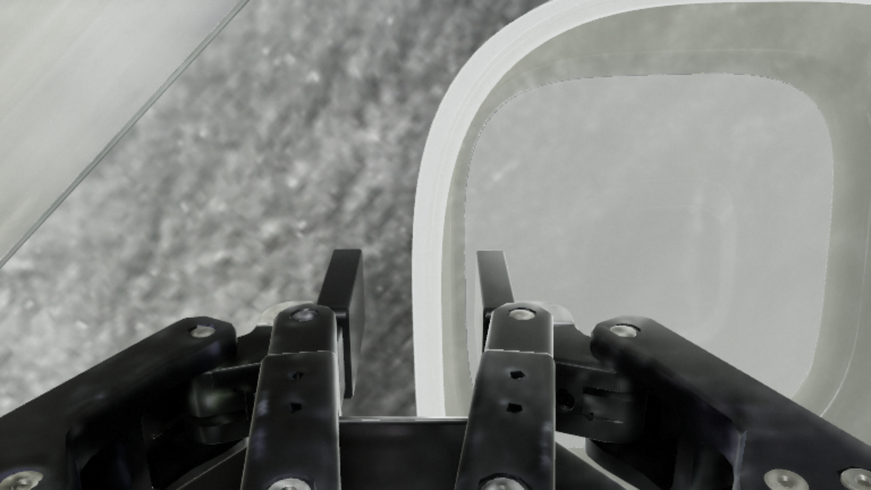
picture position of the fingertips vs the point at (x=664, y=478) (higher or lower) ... higher
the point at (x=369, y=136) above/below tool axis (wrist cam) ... up 3 centimeters
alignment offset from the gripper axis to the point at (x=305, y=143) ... left 3 centimeters; up 3 centimeters
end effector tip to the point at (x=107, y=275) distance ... 10 centimeters
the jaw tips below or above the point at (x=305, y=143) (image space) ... below
